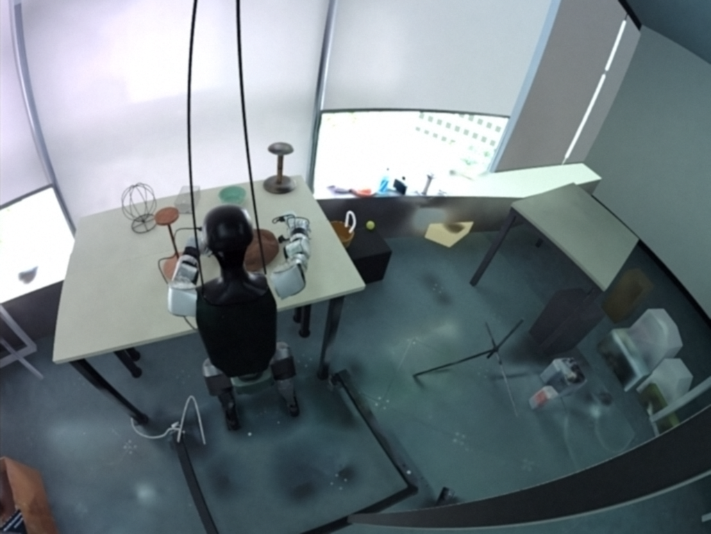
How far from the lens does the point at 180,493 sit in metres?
1.148

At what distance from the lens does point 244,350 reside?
791mm

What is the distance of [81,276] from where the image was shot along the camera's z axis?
39.19 inches

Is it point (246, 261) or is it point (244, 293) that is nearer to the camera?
point (244, 293)

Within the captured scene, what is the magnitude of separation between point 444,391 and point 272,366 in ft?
3.876

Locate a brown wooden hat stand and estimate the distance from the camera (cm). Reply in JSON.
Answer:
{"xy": [167, 215], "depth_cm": 94.5}

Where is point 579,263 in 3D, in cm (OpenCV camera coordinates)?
(130.6, -2.2, 160.1)

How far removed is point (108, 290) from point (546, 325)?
2.531 metres

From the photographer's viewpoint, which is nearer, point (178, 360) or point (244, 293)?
point (244, 293)

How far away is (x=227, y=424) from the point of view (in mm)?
1441

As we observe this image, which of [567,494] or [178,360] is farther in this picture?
[178,360]

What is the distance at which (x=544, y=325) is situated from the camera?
2049mm

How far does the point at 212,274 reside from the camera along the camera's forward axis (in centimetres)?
113.2

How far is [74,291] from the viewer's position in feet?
3.092

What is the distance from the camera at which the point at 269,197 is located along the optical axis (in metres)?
1.500

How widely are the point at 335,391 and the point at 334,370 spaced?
0.435 feet

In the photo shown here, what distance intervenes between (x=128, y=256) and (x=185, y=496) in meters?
1.139

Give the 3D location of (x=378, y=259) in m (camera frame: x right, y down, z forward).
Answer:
(0.150, -0.047, 2.109)

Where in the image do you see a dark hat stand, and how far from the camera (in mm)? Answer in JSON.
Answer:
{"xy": [289, 185], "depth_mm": 1565}
